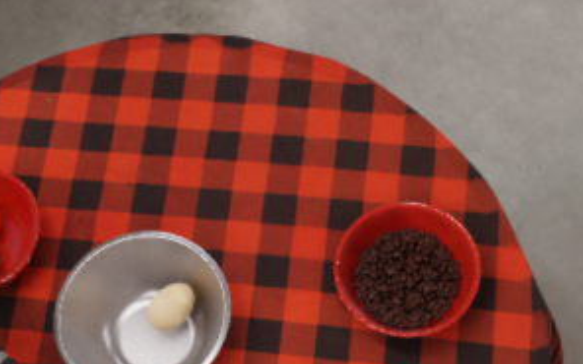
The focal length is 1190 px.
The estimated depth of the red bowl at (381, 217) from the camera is 4.5 ft.
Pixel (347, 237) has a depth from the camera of 4.4 ft.
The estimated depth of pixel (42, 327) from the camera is 4.6 ft.
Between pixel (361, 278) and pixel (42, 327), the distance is 1.2 ft.
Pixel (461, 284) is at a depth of 4.5 ft.
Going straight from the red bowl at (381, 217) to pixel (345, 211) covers 0.2 ft.
